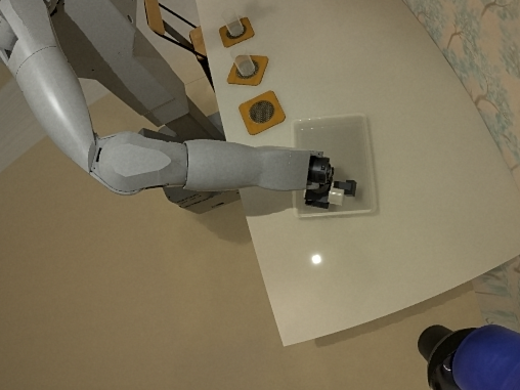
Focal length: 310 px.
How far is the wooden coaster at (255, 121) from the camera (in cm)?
111.6
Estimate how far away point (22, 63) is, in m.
0.398
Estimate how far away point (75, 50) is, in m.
0.682
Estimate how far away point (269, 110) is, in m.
1.097
